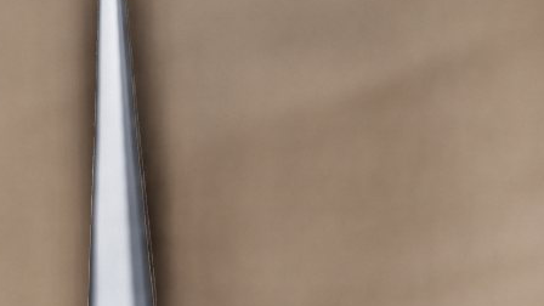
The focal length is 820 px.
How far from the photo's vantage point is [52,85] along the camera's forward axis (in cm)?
10.5

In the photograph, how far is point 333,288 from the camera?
11.6 cm

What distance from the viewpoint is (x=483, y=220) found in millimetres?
116

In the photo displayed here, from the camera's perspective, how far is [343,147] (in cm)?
11.1

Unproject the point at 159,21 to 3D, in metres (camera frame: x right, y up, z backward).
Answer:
(-0.014, 0.017, -0.105)

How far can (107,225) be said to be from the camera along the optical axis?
0.101m

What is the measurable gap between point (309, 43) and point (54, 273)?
1.82 inches

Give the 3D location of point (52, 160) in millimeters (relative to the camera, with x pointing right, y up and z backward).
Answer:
(-29, -1, -107)

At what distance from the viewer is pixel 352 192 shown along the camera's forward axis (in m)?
0.113

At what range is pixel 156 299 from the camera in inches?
4.37

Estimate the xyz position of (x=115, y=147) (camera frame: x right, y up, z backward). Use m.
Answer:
(-0.019, 0.001, -0.099)

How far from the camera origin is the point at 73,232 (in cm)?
11.0

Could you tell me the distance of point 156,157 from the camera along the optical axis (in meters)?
0.109
